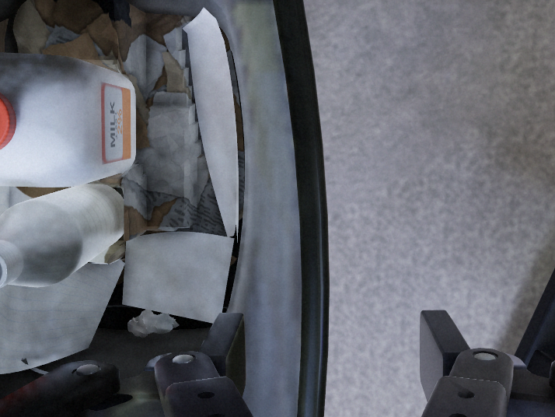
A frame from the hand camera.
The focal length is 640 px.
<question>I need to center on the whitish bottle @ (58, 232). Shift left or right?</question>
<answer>left</answer>
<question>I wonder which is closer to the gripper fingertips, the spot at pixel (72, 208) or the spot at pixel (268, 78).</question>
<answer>spot at pixel (268, 78)</answer>
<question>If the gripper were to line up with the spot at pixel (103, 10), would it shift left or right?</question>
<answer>left</answer>
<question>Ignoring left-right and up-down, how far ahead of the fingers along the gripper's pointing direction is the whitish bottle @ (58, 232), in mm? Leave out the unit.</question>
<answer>261</answer>
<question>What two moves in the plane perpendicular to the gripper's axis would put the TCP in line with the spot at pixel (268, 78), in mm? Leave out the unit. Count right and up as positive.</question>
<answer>[-21, 78]</answer>
